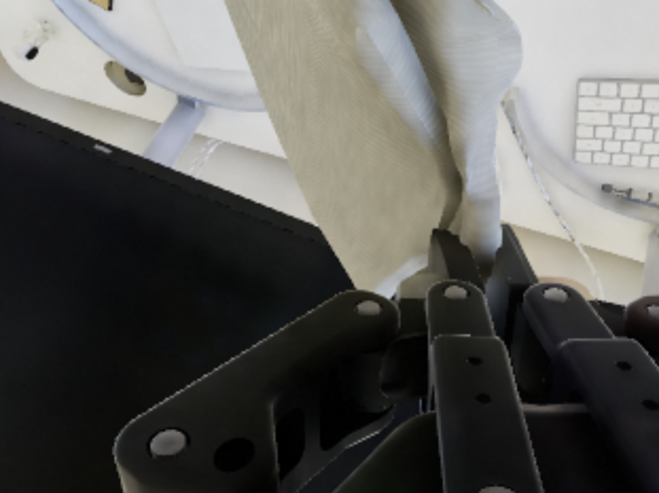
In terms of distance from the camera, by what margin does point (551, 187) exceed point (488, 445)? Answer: 66.6 centimeters
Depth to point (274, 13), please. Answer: 21.5 centimeters
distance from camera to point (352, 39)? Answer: 11.7 centimeters
